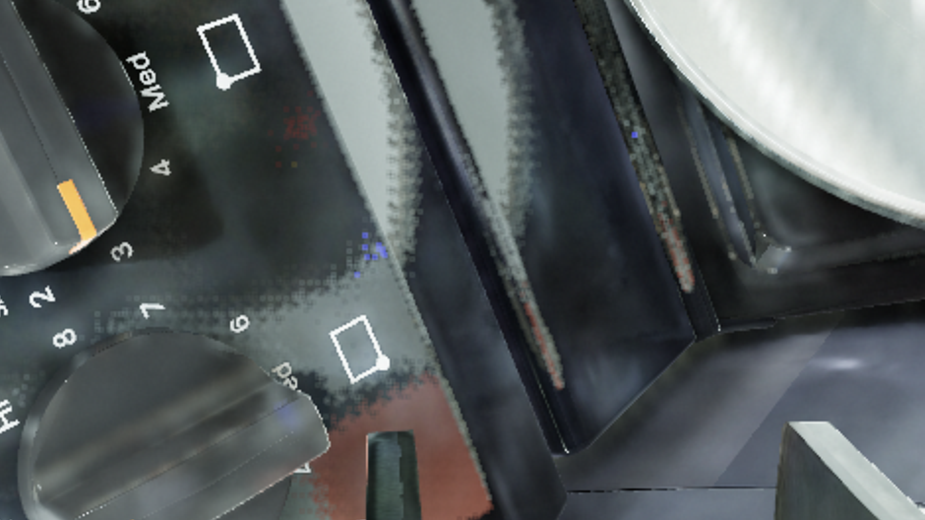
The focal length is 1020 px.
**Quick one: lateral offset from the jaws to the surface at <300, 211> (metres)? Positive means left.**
0.05

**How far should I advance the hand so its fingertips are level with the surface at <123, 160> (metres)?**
0.04

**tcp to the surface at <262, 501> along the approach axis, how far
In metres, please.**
0.04

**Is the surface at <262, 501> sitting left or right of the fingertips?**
left

